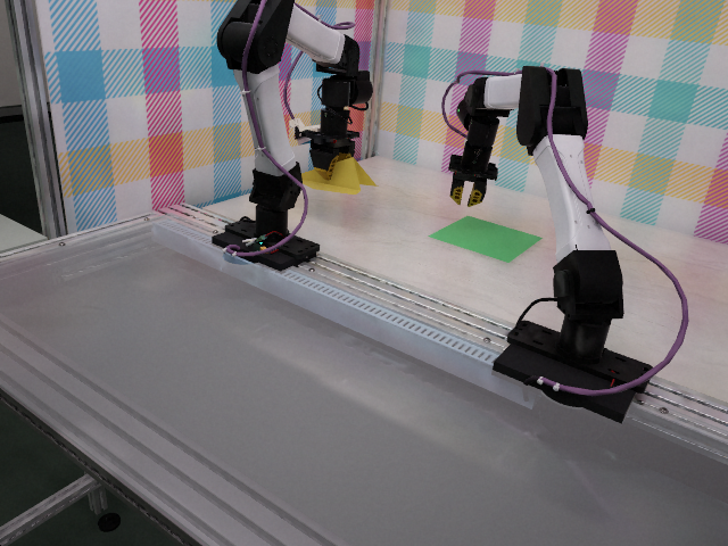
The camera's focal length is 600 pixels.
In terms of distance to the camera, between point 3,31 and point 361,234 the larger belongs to point 3,31.
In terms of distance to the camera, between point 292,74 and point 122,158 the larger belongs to point 292,74.
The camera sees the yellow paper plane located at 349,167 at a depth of one hundred twenty-four centimetres.
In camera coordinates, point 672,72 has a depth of one hundred thirty-nine centimetres.
